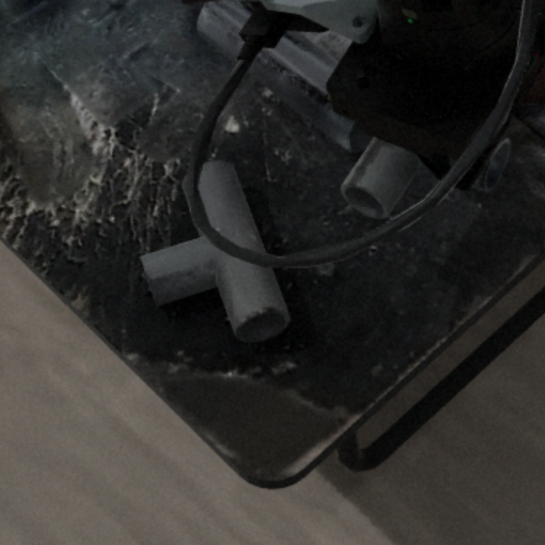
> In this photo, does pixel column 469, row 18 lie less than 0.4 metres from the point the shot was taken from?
nope
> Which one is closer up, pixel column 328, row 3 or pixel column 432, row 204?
pixel column 432, row 204
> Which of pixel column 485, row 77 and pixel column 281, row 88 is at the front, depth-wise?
pixel column 485, row 77
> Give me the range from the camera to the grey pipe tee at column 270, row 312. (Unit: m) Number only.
0.844
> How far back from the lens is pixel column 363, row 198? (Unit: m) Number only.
0.836
